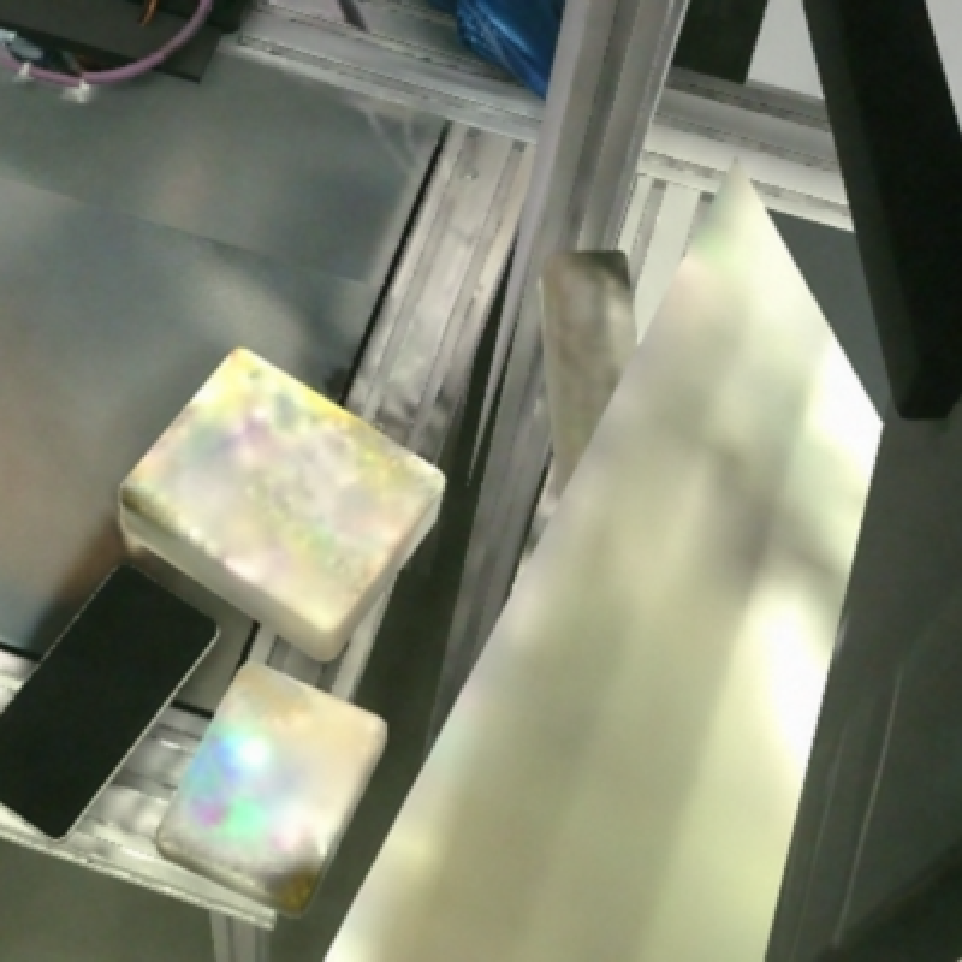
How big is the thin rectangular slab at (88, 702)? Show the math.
Physical span ≈ 14.5 cm
Edges: (7, 811), (172, 592)
Span in pixels = √((172 - 7)² + (811 - 592)²) = 274 px
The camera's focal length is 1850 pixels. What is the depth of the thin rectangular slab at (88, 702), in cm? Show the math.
Depth = focal length · physical span / span in pixels = 1850 · 14.5 / 274 = 97.9 cm
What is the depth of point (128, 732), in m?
0.973
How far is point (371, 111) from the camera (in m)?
1.166
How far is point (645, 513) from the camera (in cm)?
60.4
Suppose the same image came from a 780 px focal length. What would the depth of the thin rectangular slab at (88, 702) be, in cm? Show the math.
Depth = focal length · physical span / span in pixels = 780 · 14.5 / 274 = 41.3 cm
